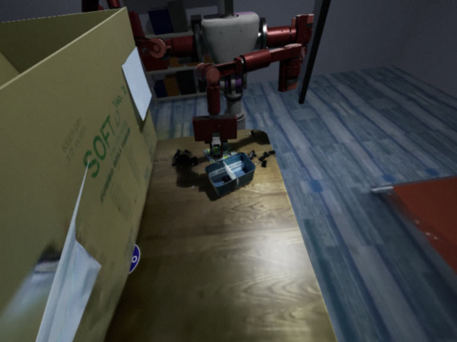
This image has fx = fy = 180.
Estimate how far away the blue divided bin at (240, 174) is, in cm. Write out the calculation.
True size: about 22.0 cm
Opposite edges: (210, 182), (252, 162)
Apparent size = sqrt((252 - 210)^2 + (182 - 162)^2) = 47 px
Distance = focal length * true size / apparent size = 180 * 22.0 / 47 = 84.3 cm
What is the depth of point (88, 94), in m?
0.418
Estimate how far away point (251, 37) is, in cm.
87.4
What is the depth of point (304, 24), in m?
0.864
